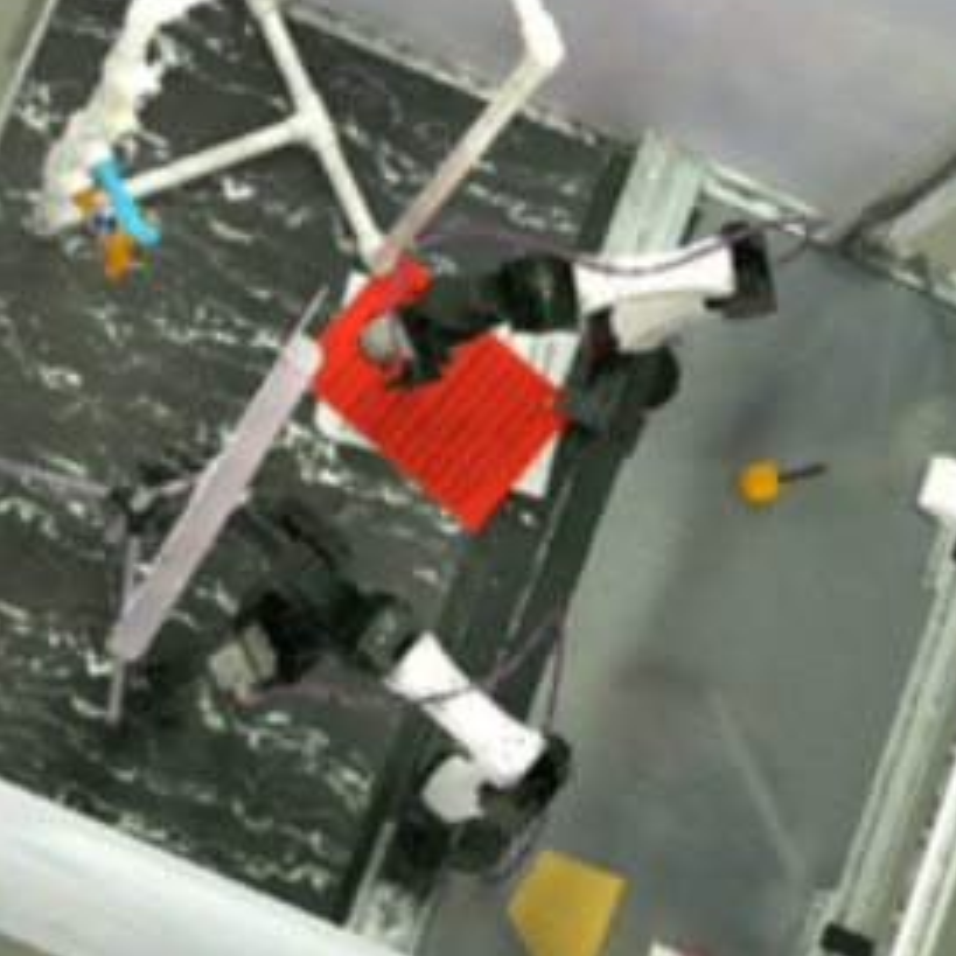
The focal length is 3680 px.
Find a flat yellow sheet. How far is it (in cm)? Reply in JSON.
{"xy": [565, 915], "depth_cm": 437.9}
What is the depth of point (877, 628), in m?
4.554
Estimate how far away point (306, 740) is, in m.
4.362
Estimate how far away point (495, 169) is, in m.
4.587
